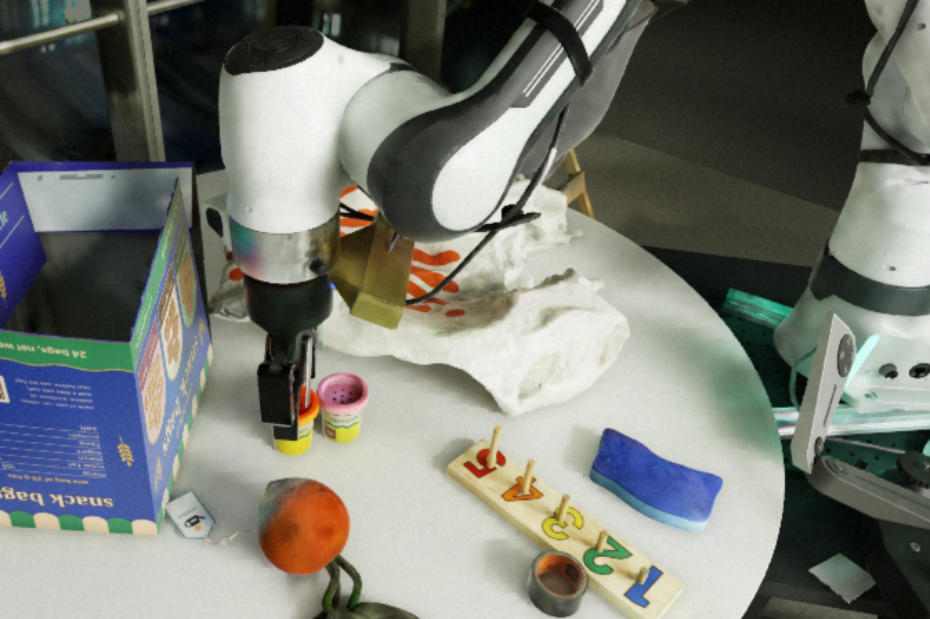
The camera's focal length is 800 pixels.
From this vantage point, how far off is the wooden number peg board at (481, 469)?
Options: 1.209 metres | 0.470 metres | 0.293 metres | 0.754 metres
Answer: 0.754 metres
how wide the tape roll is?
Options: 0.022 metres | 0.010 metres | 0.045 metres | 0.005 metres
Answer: 0.045 metres
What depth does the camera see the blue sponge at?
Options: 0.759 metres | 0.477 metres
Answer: 0.759 metres
